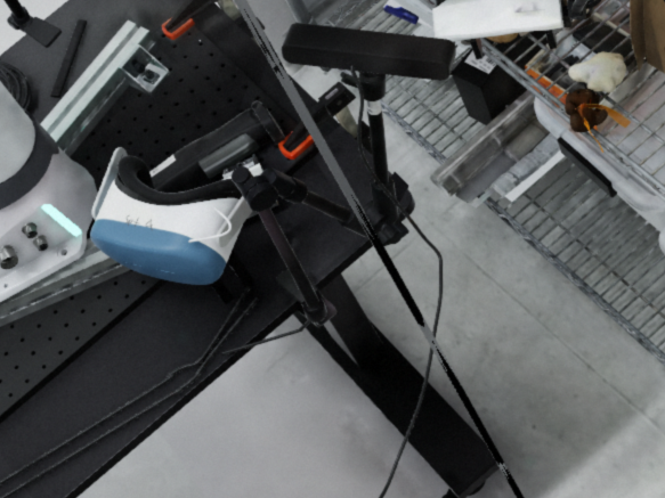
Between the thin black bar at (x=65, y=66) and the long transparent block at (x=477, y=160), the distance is 0.74 metres.
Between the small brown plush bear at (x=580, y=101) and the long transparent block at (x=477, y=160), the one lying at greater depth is the long transparent block.
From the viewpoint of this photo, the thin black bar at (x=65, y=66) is 2.26 metres away.
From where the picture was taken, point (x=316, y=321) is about 1.95 metres away.
